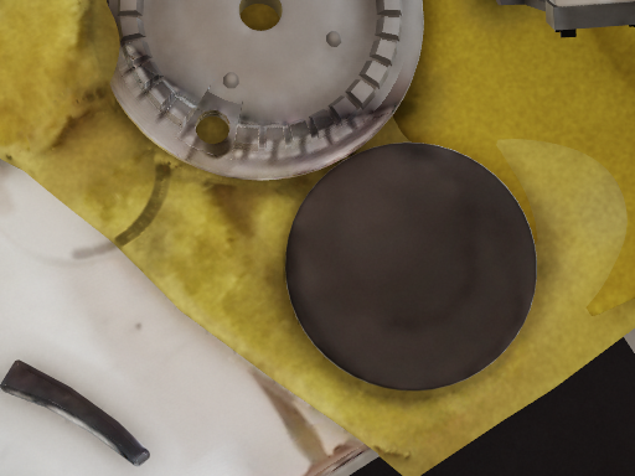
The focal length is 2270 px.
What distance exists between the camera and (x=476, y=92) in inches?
27.34

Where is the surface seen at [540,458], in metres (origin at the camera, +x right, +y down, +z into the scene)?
(0.150, 0.149, 1.531)

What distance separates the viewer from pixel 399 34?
686mm

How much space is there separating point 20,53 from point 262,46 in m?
0.07

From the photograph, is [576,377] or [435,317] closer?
[435,317]

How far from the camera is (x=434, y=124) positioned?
0.69 metres

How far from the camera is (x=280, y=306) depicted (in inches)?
26.79

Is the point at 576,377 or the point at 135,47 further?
the point at 576,377

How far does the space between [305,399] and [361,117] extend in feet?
0.28

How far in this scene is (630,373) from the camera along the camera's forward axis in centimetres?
154.5

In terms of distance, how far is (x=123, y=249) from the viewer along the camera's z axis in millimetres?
681

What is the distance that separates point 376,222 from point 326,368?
0.152ft

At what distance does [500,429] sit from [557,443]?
40 millimetres

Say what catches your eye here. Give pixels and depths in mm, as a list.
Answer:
- medium burner cap (423, 294): 678 mm

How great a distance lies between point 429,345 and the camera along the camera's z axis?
0.68 meters

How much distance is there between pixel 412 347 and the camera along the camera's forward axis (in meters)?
0.68

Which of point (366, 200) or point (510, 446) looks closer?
point (366, 200)

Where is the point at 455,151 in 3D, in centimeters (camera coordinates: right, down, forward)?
(4.2, -2.6, 68.8)
